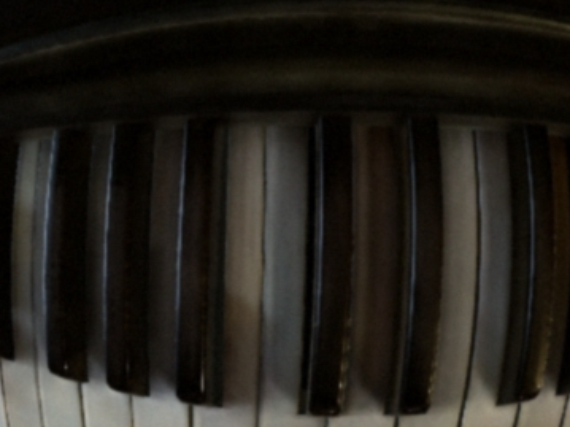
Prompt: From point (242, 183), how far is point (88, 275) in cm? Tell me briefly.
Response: approx 6.7 cm

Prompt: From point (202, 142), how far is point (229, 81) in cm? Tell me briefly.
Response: approx 2.4 cm

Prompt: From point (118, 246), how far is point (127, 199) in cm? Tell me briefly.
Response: approx 1.6 cm

